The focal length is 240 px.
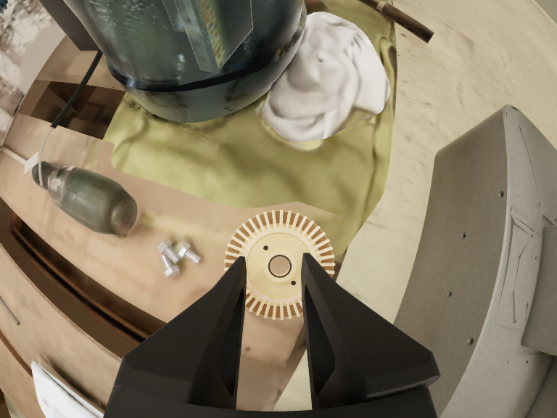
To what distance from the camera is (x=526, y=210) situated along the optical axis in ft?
0.599

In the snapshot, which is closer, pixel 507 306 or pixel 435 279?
pixel 507 306

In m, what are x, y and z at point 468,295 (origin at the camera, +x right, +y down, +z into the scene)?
(0.220, 0.101, 0.205)

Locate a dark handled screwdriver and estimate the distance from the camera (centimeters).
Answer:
[102, 213], 10.2 centimeters

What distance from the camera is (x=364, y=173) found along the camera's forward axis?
142 millimetres

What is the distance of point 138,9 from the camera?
0.055 m

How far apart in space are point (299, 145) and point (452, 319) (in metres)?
0.270

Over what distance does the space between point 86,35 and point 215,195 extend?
0.148 m

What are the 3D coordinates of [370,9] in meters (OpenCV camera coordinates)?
(0.090, -0.196, 0.167)

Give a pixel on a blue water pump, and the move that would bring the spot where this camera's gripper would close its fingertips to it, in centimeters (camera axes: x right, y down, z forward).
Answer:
(215,67), offset (-1.6, -6.8, -5.3)

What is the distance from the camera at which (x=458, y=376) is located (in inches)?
6.24

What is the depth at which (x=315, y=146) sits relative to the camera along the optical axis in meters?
0.141

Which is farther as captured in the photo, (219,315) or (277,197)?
(277,197)

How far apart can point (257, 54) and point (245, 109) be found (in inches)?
1.85

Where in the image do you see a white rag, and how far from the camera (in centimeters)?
(324, 104), 12.0 centimeters

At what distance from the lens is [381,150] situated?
0.482 feet

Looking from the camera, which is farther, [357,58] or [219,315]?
[357,58]

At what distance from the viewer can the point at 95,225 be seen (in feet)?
0.341

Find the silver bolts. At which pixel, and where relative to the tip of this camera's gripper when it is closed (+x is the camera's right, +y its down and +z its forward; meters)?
(171, 269), offset (-0.057, 0.007, 0.007)

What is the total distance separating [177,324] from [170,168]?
0.108 meters

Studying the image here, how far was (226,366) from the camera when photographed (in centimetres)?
8.2
